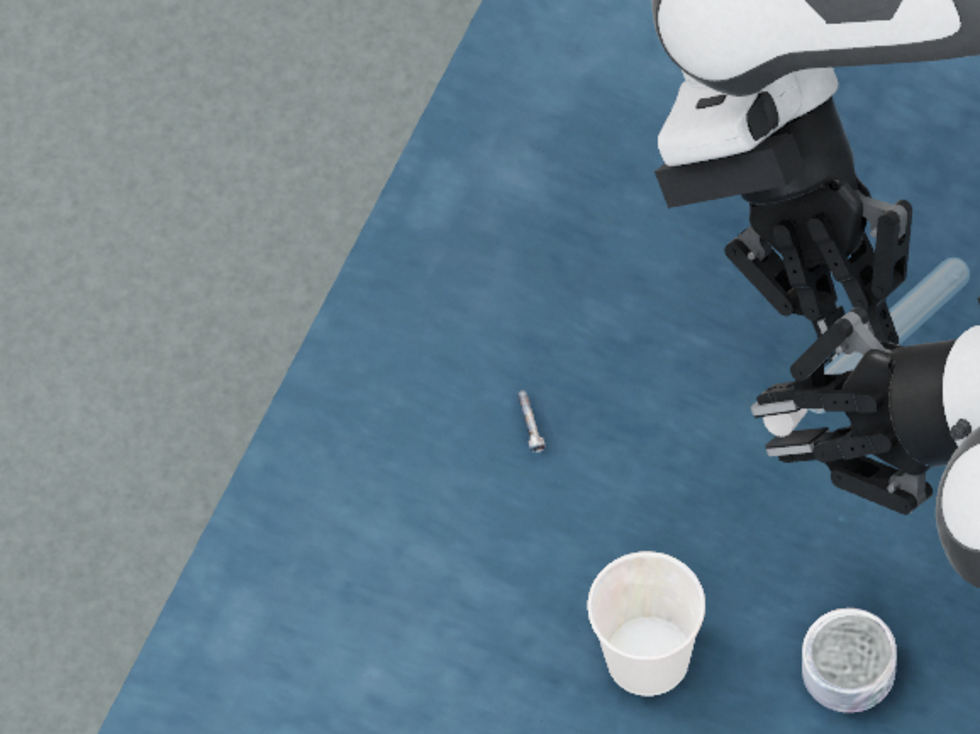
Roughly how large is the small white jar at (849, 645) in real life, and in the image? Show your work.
Physical size ≈ 6.3 cm
Opposite edges: (849, 608), (849, 704)
Size in pixels = 704 - 608 = 96 px
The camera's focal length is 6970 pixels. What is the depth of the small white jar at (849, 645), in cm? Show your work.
Depth = focal length * physical size / size in pixels = 6970 * 6.3 / 96 = 457.4 cm
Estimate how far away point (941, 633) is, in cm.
452.3
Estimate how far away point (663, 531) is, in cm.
455.4
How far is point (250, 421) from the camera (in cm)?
540.4
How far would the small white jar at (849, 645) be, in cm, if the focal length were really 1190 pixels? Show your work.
Depth = focal length * physical size / size in pixels = 1190 * 6.3 / 96 = 78.1 cm
